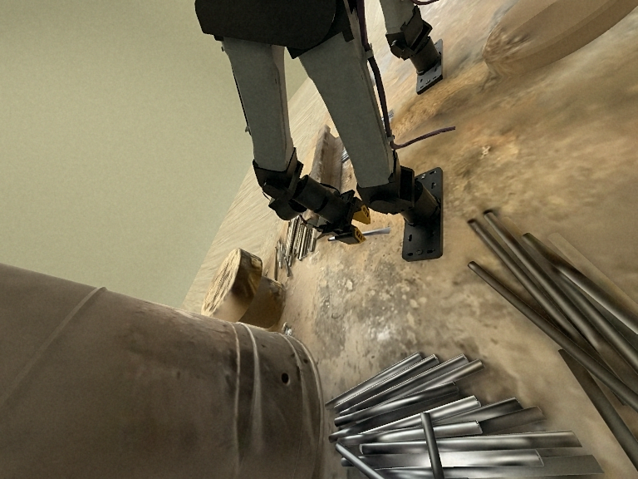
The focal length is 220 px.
[request] Compute the depth of the mottled mushroom-shaped stand @ (261, 298) in camera coordinates.
A: 1631 millimeters B: 1017 millimeters C: 634 millimeters D: 2616 millimeters
[reply] C
[request] Find the distance between pixel (232, 370) and the mottled mushroom-shaped stand @ (261, 298).
A: 286 millimeters B: 499 millimeters
[reply] A
[request] the depth at pixel (406, 22)?
A: 304 millimeters B: 557 millimeters C: 166 millimeters
[reply] B
[request] Depth of pixel (613, 289) from the viewer?
A: 214 millimeters B: 66 millimeters C: 119 millimeters D: 387 millimeters
[reply] A
[request] I'm trying to figure out if pixel (232, 370) or pixel (521, 441) is closer to the camera. Which?
A: pixel (521, 441) B: pixel (232, 370)
[reply] A
[request] What's the camera depth reading for pixel (260, 145)?
A: 153 millimeters B: 334 millimeters
[reply] B
